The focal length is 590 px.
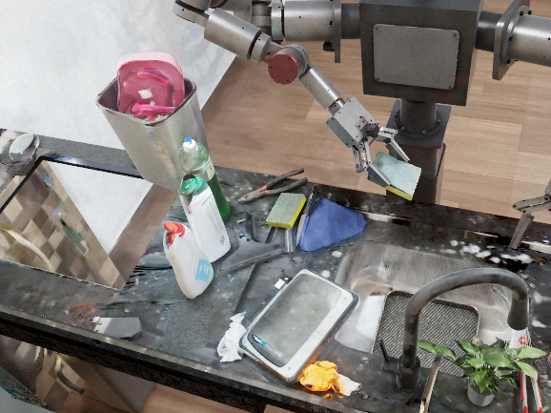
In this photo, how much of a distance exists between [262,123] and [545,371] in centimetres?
225.6

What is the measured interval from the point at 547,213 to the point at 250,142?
1.50 meters

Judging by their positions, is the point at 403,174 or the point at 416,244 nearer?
the point at 403,174

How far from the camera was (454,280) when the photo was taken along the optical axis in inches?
37.80

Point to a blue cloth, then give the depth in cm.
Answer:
[327, 218], 154.9 cm

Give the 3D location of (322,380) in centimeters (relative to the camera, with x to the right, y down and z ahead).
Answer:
(10.0, 36.7, 123.4)

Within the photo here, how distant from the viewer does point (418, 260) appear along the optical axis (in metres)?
1.51

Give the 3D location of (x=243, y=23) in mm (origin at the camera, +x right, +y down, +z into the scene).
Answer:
(-68, -390, 1279)

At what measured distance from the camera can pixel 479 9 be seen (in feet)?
4.49

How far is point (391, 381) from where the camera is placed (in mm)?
1272

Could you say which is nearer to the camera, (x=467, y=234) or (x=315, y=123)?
(x=467, y=234)

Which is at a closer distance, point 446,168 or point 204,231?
point 204,231

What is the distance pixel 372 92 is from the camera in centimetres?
160.6

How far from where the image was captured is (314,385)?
123.6 centimetres

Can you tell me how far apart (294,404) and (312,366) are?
0.292ft

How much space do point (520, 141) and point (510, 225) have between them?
62.44 inches

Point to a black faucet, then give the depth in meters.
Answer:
(404, 381), 1.219 meters

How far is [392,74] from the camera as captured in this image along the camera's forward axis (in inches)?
60.27

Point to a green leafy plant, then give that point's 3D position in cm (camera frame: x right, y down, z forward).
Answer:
(487,378), at (42.6, 34.5, 116.4)

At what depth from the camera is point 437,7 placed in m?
1.35
